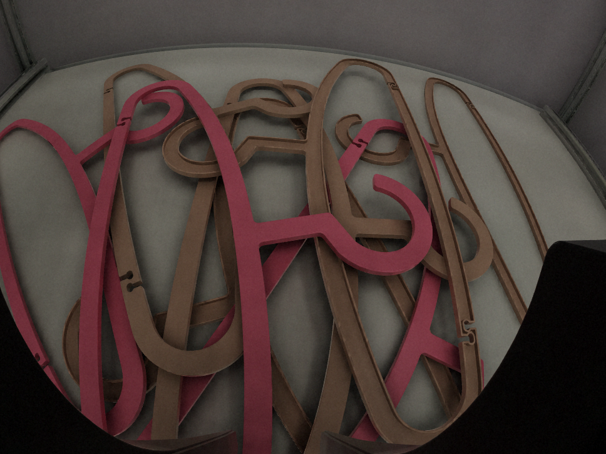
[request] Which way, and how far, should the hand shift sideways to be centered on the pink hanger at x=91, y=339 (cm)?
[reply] 10.4 cm to the left
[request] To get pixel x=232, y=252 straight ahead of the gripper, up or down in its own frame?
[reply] up
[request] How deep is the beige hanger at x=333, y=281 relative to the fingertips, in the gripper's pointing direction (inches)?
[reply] 3.0 in
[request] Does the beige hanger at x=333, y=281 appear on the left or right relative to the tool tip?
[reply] right
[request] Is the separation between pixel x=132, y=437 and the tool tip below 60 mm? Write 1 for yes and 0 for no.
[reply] 0
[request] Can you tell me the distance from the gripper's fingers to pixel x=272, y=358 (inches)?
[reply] 2.4 in
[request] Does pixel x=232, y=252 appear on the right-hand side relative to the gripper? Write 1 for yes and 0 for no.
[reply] 0
